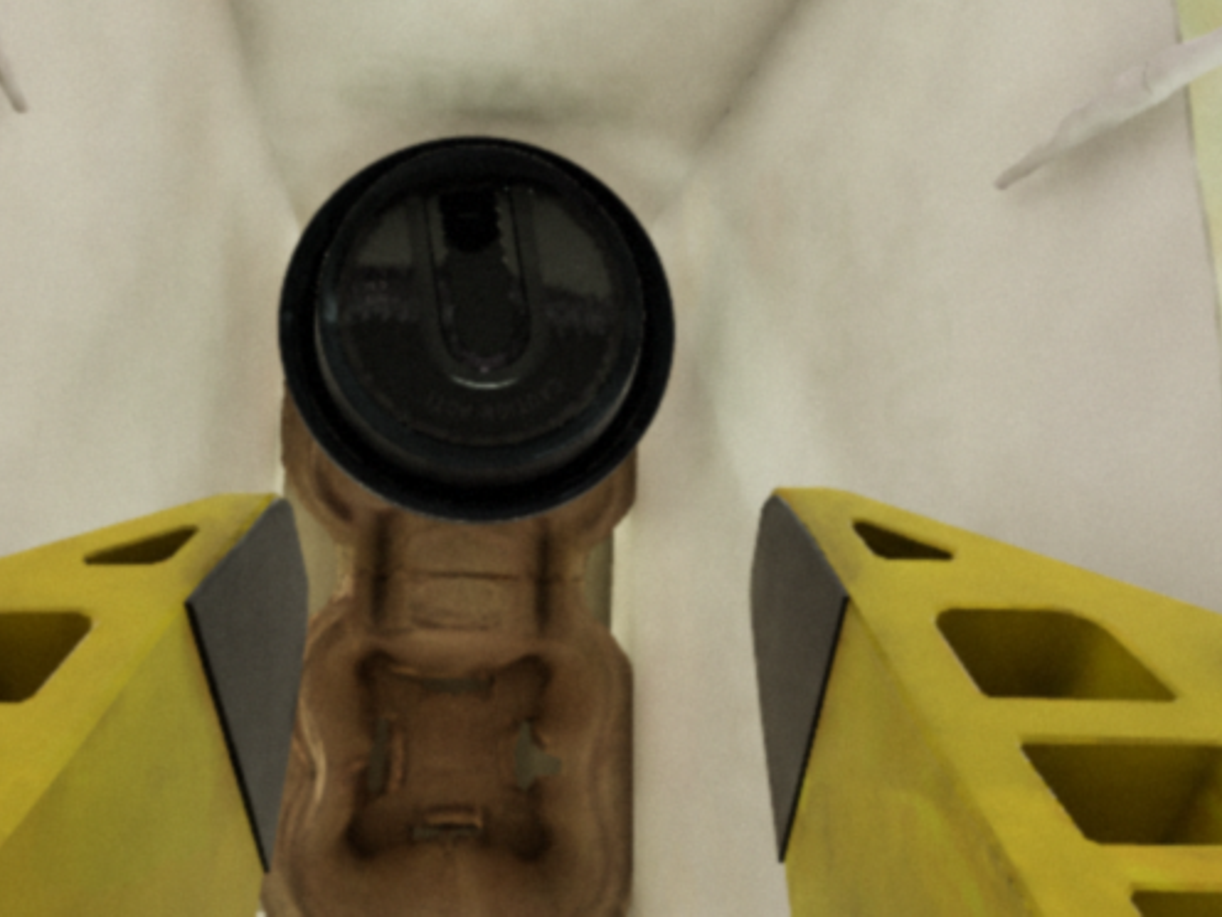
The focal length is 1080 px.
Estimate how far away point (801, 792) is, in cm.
7.7
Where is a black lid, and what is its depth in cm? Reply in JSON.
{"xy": [476, 306], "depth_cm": 23.2}
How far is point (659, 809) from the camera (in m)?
0.269
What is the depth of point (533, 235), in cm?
23.7
